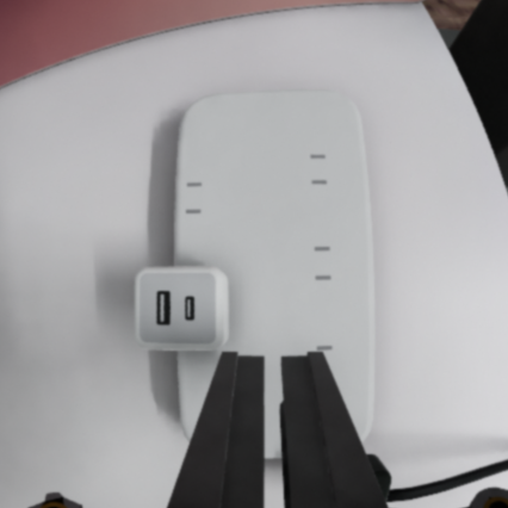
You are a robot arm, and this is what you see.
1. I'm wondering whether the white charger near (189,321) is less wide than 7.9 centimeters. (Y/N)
Y
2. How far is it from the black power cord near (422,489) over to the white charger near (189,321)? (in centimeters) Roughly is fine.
13 centimeters
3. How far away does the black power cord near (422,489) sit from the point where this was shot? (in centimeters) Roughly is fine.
About 13 centimeters.
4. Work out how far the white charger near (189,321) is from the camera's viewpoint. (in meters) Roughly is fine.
0.13 meters, roughly.
